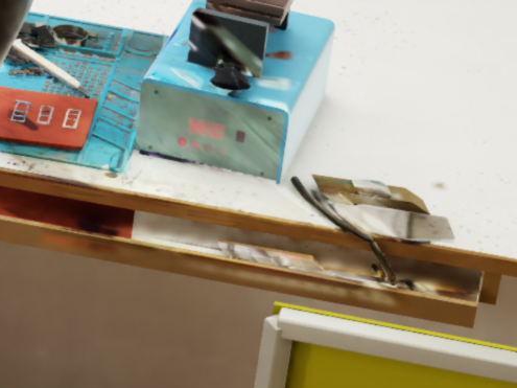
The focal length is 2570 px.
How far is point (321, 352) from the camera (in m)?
2.30
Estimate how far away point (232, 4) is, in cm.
268.9
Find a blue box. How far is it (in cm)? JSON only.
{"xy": [206, 83], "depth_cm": 266.6}
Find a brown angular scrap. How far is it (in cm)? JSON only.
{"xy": [352, 195], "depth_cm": 266.7}
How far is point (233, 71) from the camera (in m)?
2.66
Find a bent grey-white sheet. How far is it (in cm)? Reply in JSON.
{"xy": [398, 227], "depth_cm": 263.6}
